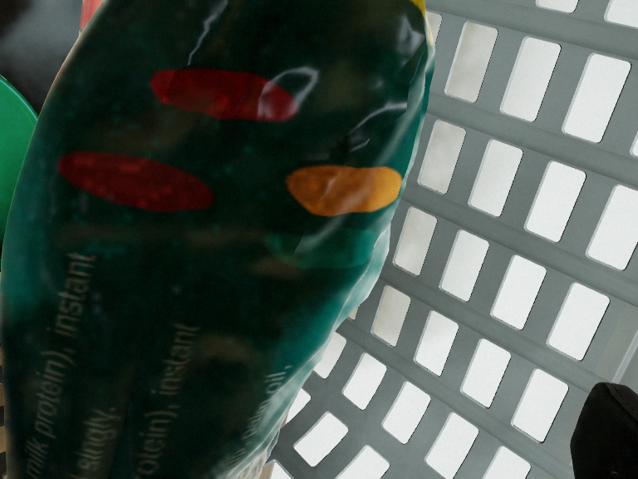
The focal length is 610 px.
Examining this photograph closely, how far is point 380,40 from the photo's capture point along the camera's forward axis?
6.4 cm

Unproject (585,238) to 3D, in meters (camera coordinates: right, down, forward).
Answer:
(0.089, 0.000, 0.205)

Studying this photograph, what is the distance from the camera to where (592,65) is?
350mm

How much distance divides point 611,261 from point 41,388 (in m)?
0.345

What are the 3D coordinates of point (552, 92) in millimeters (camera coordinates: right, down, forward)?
(78, -49, 204)

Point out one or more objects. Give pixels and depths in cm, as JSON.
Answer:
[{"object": "dark grey plastic basket", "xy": [600, 160], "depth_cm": 19.7}]

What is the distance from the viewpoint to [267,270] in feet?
0.246

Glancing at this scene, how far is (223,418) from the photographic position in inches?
3.28

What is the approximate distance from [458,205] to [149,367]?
17.4 cm

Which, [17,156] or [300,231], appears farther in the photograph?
[17,156]

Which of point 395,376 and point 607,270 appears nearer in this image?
point 607,270

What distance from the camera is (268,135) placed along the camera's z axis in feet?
0.217

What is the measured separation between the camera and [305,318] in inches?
3.17

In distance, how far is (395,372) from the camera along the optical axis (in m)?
0.261

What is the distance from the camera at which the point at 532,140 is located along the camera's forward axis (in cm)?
21.0

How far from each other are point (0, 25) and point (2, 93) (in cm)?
12.0

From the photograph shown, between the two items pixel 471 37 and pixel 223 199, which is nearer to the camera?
pixel 223 199

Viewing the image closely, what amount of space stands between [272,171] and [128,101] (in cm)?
1.7
